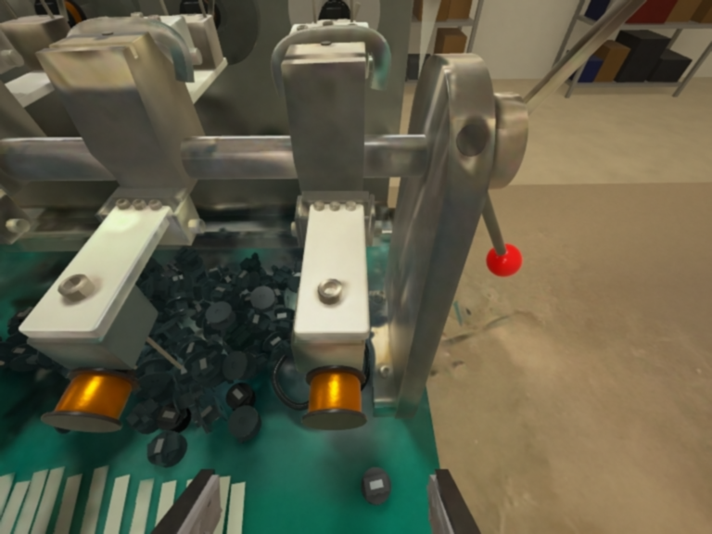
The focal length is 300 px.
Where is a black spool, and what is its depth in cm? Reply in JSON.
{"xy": [372, 482], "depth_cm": 28.7}
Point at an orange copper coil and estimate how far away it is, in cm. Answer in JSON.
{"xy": [335, 393], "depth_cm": 12.7}
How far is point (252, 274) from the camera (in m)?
0.444
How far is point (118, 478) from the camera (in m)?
0.306
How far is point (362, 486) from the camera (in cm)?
28.9
